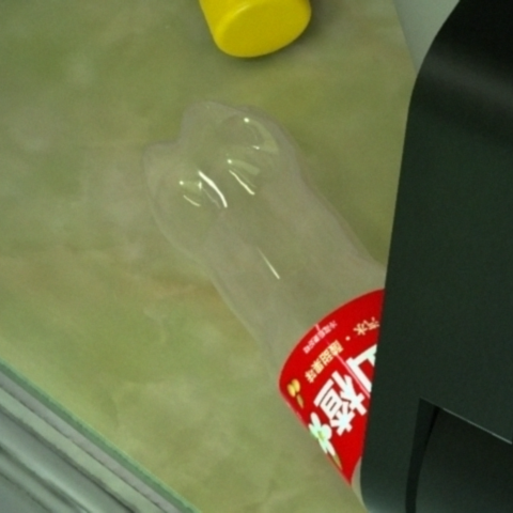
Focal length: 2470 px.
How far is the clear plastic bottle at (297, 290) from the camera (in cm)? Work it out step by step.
Physical size ≈ 5.1 cm
Endpoints: (246, 329), (362, 243)
Size in pixels = √((362 - 246)² + (329 - 243)²) = 144 px
Distance = focal length · physical size / size in pixels = 2470 · 5.1 / 144 = 87.5 cm
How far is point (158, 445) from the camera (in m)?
0.904
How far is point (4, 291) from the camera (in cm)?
94.9
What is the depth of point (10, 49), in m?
1.010
